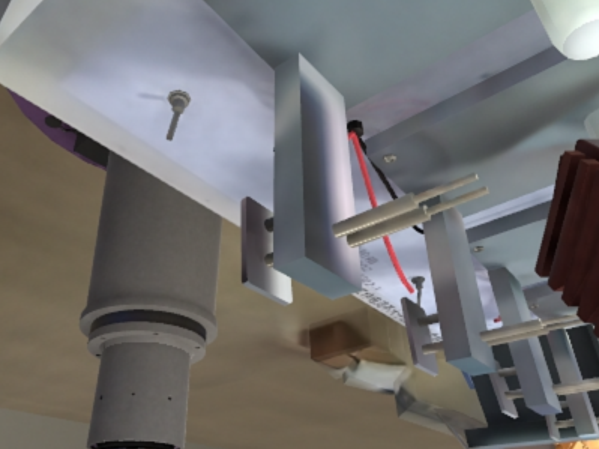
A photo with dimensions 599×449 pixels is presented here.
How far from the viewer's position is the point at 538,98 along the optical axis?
0.19m

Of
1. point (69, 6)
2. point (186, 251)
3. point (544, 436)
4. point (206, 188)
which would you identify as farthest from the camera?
point (186, 251)

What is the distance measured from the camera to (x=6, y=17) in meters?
0.18

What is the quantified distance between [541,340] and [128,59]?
1.660 ft

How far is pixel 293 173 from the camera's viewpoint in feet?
0.45

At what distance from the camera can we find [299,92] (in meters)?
0.15

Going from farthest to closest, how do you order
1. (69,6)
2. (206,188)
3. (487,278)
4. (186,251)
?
(186,251)
(487,278)
(206,188)
(69,6)

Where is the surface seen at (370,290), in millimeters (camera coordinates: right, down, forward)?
(45, 42, 336)

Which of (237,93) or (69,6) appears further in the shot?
(237,93)

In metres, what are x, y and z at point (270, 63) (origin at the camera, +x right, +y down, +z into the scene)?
(-0.009, -0.052, 0.164)

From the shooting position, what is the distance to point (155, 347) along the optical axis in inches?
21.52

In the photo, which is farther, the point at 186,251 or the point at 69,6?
the point at 186,251

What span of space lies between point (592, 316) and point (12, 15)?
19.2 centimetres

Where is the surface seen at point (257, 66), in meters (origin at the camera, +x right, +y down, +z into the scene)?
(-0.015, -0.055, 0.177)

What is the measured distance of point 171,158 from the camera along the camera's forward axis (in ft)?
0.71

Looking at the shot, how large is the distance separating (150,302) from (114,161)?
8.79 inches

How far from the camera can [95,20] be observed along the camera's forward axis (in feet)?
0.52

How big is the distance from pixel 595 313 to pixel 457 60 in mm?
128

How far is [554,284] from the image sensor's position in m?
0.08

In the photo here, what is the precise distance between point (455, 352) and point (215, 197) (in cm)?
12.3

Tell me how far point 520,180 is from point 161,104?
15.2 cm

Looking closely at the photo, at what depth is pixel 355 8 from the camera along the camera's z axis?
149 millimetres
